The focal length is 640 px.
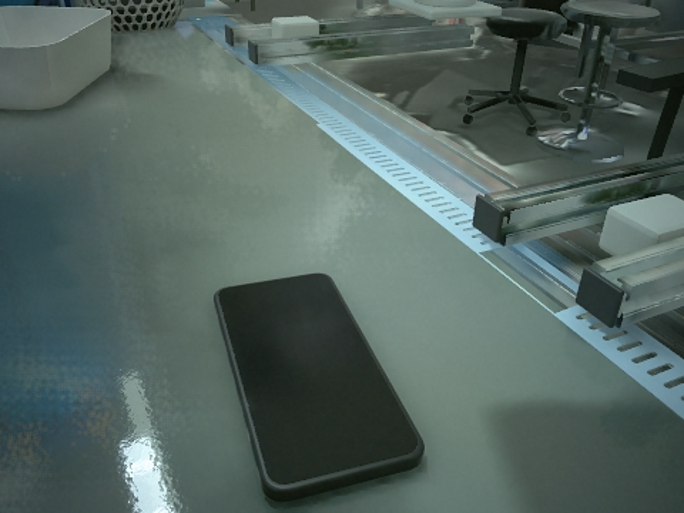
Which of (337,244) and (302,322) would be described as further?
(337,244)

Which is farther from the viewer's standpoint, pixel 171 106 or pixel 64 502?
pixel 171 106

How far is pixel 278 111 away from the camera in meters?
0.71

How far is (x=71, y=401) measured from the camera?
321 millimetres

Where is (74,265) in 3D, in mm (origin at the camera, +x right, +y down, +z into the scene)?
(-180, 6, 429)

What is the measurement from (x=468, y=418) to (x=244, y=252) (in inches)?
8.03

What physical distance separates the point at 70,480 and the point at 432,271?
0.828 feet

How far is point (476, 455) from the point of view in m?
0.30

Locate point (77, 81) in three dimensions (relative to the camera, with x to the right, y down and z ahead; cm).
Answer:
(-30.4, -20.1, 73.3)

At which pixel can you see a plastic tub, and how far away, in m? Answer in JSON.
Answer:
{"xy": [74, 46], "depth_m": 0.709}

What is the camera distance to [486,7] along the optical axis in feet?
3.21

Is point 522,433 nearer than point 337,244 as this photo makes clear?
Yes

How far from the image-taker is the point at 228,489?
0.28m

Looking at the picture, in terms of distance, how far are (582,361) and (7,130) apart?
582 millimetres

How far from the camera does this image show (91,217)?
488 mm

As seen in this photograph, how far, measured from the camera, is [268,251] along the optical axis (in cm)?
45.0

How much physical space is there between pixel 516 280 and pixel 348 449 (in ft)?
0.64

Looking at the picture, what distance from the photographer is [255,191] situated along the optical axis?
1.749 feet

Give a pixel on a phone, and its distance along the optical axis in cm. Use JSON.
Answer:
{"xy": [319, 399], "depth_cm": 31.1}
